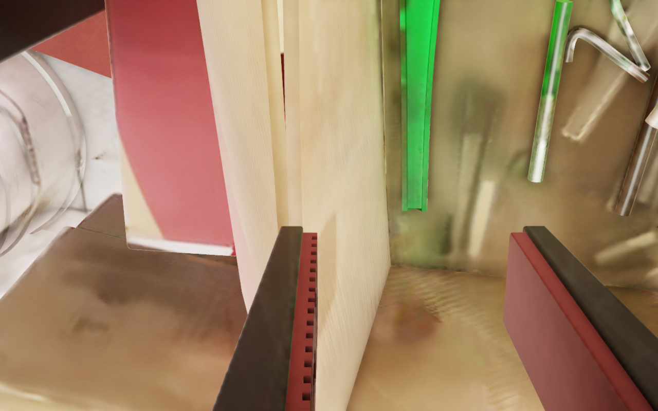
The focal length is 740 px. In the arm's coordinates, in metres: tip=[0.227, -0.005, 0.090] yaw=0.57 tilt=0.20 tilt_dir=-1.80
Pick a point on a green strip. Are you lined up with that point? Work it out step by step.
Green strip: at (416, 88)
Where the gripper would land: (429, 70)
Offset right in the image ≈ -0.005 m
Offset up in the image ≈ -0.008 m
Image right, in the arm's axes = (cos(yaw), sin(yaw)) = (cos(0.57), sin(0.57)) = (0.842, 0.540)
Image up, in the arm's axes = (-sin(yaw), cos(yaw)) = (-0.540, 0.842)
Move = offset right × image right + offset up × image up = -0.005 × (0.842, 0.540) + (-0.008) × (-0.540, 0.842) = (0.000, -0.009) m
Target = tip + move = (0.227, -0.005) + (0.000, -0.009) = (0.227, -0.014) m
Length of the move = √(0.000² + (-0.009)²) = 0.009 m
Lined up (within 0.02 m)? 0.009 < 0.02, so yes
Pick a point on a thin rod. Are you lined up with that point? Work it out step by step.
Thin rod: at (561, 19)
Where the gripper would land: (429, 70)
Offset right in the image ≈ 0.049 m
Offset up in the image ≈ 0.021 m
Image right, in the arm's axes = (cos(yaw), sin(yaw)) = (cos(0.57), sin(0.57)) = (0.842, 0.540)
Image up, in the arm's axes = (-sin(yaw), cos(yaw)) = (-0.540, 0.842)
Move = offset right × image right + offset up × image up = 0.049 × (0.842, 0.540) + 0.021 × (-0.540, 0.842) = (0.030, 0.044) m
Target = tip + move = (0.227, -0.005) + (0.030, 0.044) = (0.257, 0.039) m
Length of the move = √(0.030² + 0.044²) = 0.053 m
Lined up (within 0.02 m)? 0.053 ≥ 0.02, so no
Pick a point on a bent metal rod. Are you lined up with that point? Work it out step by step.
Bent metal rod: at (642, 73)
Where the gripper would land: (429, 70)
Offset right in the image ≈ 0.082 m
Offset up in the image ≈ 0.001 m
Image right, in the arm's axes = (cos(yaw), sin(yaw)) = (cos(0.57), sin(0.57)) = (0.842, 0.540)
Image up, in the arm's axes = (-sin(yaw), cos(yaw)) = (-0.540, 0.842)
Move = offset right × image right + offset up × image up = 0.082 × (0.842, 0.540) + 0.001 × (-0.540, 0.842) = (0.069, 0.045) m
Target = tip + move = (0.227, -0.005) + (0.069, 0.045) = (0.296, 0.040) m
Length of the move = √(0.069² + 0.045²) = 0.082 m
Lined up (within 0.02 m)? 0.082 ≥ 0.02, so no
